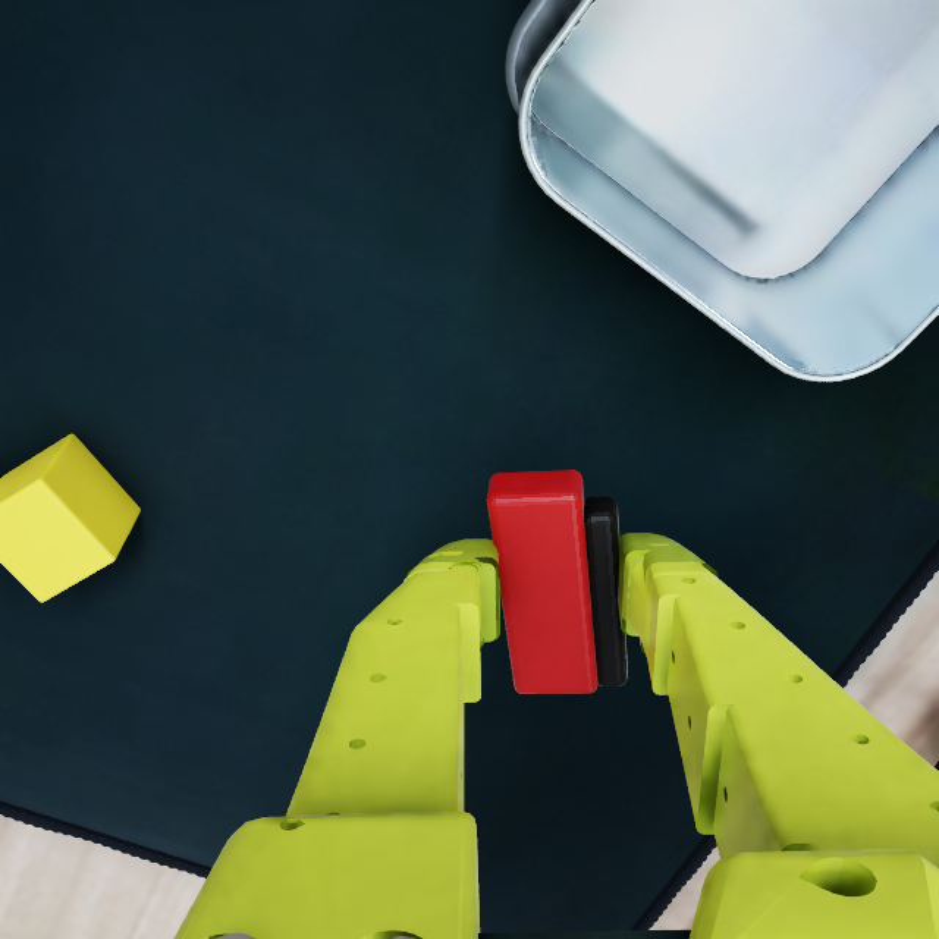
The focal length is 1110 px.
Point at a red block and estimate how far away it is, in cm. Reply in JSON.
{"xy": [561, 539], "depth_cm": 13.4}
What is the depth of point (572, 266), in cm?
18.7
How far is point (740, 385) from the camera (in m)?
0.197
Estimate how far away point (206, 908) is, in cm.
6.9
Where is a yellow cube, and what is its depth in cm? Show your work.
Position in the image: (50, 533)
Edge pixels: (4, 567), (108, 474)
Size in the image = √((108 − 4)² + (567 − 474)²) = 140 px
True size ≈ 2.4 cm
Depth = focal length × true size ÷ size in the image = 1110 × 2.4 ÷ 140 = 19.0 cm
